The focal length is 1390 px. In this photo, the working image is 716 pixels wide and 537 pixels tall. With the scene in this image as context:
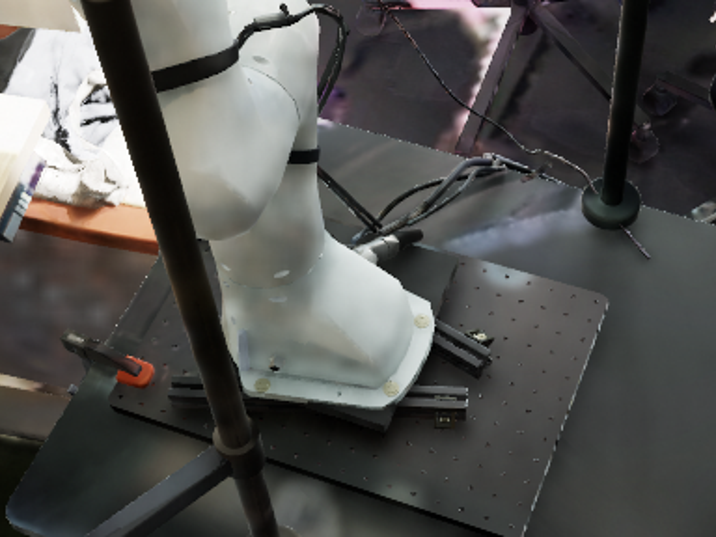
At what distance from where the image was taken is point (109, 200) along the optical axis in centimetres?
203.7

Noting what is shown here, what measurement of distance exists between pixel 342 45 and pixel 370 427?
39.4 cm

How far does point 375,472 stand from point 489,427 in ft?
0.409

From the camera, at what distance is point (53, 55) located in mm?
2150

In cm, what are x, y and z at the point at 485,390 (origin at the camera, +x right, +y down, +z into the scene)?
(13.2, 12.6, 143.3)

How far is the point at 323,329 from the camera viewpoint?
1.351 m

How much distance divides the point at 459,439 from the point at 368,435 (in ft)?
0.306

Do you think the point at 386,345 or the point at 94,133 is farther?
the point at 94,133

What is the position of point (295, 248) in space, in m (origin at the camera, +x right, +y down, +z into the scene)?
(-0.058, -0.018, 1.288)

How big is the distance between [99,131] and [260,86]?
1016 millimetres

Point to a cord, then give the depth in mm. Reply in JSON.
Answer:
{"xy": [457, 172], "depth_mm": 1535}

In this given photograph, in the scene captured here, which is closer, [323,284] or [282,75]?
[282,75]

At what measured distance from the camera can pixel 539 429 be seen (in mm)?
1400

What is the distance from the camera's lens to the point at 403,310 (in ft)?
4.596

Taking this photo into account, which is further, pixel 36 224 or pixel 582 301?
pixel 36 224

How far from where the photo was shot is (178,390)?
1.434 metres

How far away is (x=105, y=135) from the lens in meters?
2.103

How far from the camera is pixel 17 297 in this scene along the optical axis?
7.452 ft
